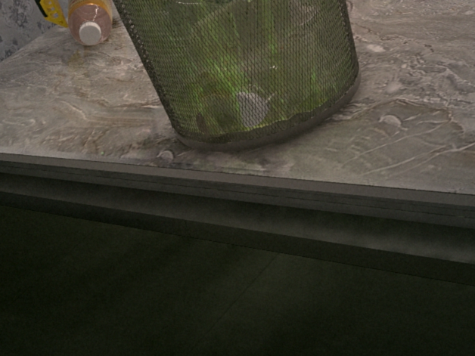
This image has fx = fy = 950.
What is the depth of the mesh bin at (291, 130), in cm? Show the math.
True size ≈ 21.4 cm
Edge pixels: (143, 64), (347, 9)
Size in pixels = sqrt((347 - 143)^2 + (64 - 9)^2) = 211 px
Distance from the camera = focal length * true size / size in pixels = 950 * 21.4 / 211 = 96.4 cm
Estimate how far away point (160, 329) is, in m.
2.046
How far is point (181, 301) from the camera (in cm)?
211.1
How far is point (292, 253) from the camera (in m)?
0.903
